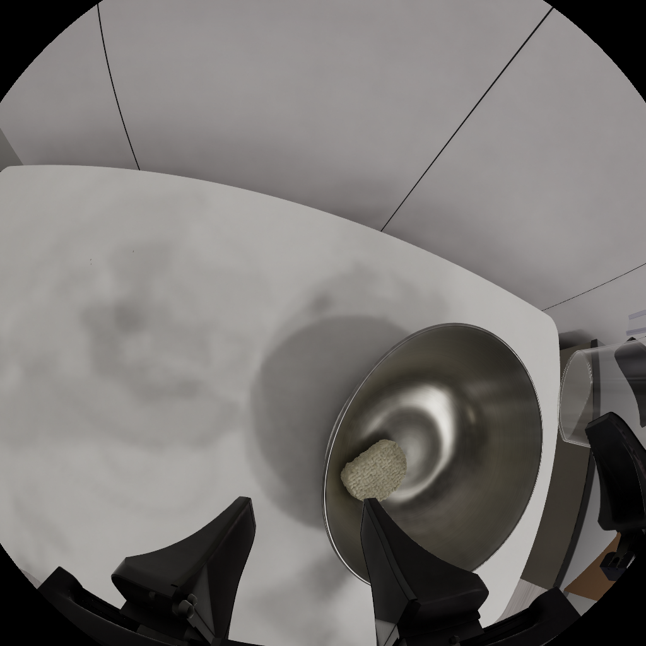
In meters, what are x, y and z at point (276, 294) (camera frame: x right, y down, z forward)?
(-0.045, -0.028, 0.259)

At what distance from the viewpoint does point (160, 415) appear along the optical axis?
0.20 m

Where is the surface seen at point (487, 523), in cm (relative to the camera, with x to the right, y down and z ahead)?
(15.8, 19.2, 17.3)

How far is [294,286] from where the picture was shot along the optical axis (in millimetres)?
265

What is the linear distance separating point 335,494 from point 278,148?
0.36 meters

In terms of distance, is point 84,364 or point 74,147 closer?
point 84,364

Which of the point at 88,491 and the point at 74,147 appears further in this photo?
the point at 74,147

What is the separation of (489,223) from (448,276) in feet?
0.31

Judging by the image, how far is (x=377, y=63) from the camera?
0.493 feet

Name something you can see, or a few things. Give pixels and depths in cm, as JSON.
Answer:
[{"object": "rice", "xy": [387, 472], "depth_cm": 21.1}]

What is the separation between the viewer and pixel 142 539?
0.517ft

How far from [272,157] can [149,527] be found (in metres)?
0.42

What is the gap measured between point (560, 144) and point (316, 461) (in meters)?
0.40

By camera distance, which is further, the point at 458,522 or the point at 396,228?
the point at 396,228

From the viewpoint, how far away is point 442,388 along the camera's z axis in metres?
0.26

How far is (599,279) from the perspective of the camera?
285 millimetres

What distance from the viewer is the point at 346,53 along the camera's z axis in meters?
0.15

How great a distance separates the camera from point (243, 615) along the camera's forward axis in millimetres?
152
